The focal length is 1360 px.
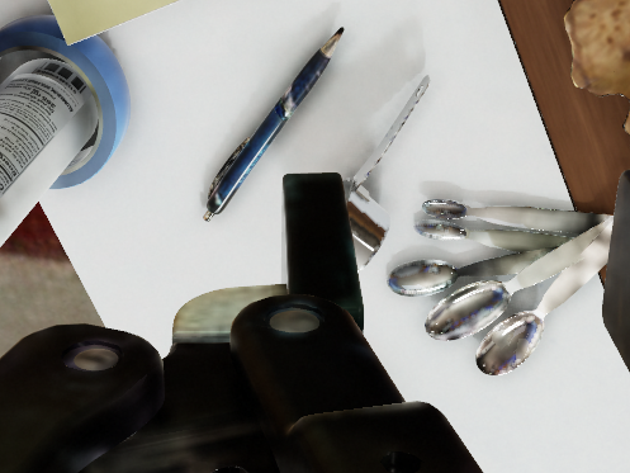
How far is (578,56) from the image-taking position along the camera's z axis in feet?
2.131

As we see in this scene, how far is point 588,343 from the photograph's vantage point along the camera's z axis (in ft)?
2.557

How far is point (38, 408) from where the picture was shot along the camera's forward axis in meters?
0.111

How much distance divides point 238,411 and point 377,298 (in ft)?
2.205

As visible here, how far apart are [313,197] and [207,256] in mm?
645

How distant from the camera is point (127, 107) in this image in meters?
0.756

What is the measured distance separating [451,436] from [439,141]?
2.117ft

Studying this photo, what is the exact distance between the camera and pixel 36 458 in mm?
105

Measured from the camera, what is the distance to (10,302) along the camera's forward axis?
1.342m

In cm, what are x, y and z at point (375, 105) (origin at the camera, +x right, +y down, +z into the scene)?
(3.2, -7.0, 73.8)

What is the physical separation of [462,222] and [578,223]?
0.204 feet

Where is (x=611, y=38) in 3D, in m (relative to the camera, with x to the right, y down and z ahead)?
(0.137, -0.092, 0.649)

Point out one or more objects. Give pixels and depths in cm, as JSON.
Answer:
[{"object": "silver measuring utensil", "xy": [364, 218], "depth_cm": 72.8}, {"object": "blue pen", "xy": [309, 79], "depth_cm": 72.5}]

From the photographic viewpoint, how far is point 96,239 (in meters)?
0.809

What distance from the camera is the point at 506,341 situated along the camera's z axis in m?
0.786
